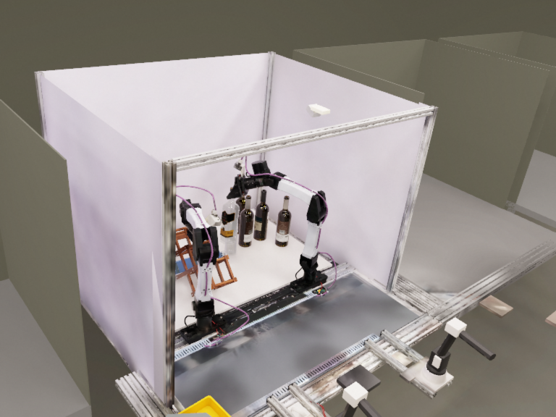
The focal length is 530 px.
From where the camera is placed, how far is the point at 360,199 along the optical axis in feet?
8.710

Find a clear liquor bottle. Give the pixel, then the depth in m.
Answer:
(227, 221), 2.551 m

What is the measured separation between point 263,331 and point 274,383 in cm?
29.4

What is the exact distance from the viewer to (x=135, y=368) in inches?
81.05

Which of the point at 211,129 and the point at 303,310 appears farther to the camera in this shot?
the point at 211,129

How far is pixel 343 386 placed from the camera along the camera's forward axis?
203.6cm

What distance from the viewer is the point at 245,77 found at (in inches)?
112.12

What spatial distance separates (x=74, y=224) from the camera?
7.387 ft

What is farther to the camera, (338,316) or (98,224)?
(338,316)

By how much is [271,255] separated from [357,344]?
0.748 meters

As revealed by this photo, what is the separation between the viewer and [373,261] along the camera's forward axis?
2686 mm

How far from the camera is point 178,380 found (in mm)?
1998

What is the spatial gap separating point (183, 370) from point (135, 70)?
1334mm

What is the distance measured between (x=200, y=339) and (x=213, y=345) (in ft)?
0.201

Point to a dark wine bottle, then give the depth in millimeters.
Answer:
(247, 232), 2809 millimeters

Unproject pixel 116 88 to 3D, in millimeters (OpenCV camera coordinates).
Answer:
(-728, -539, 2402)

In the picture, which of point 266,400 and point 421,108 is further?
point 421,108

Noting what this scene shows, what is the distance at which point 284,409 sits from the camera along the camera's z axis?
1.886 m

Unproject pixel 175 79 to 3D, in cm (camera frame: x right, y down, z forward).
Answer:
(-49.5, -62.1, 258.0)
